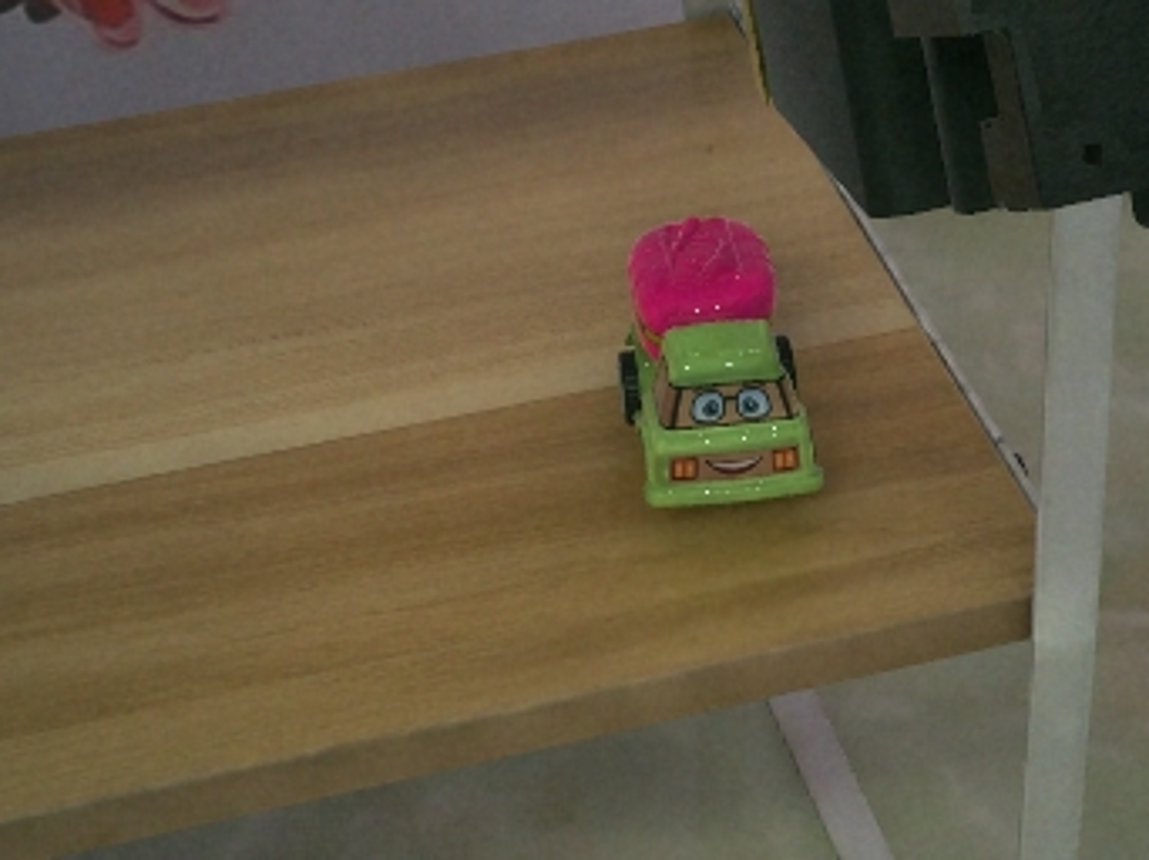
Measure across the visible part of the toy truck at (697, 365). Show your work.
Actual span: about 3.2 cm
Edges: (618, 384), (788, 345)
Apparent span = sqrt((788 - 618)^2 + (384 - 345)^2) = 174 px
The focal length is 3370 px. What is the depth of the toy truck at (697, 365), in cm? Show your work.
Distance from the camera = focal length * actual span / apparent span = 3370 * 3.2 / 174 = 62.0 cm
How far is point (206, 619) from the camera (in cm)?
57.0
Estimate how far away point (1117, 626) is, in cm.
81.0
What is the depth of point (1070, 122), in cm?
31.6
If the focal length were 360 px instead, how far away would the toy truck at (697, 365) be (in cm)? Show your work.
Distance from the camera = focal length * actual span / apparent span = 360 * 3.2 / 174 = 6.6 cm
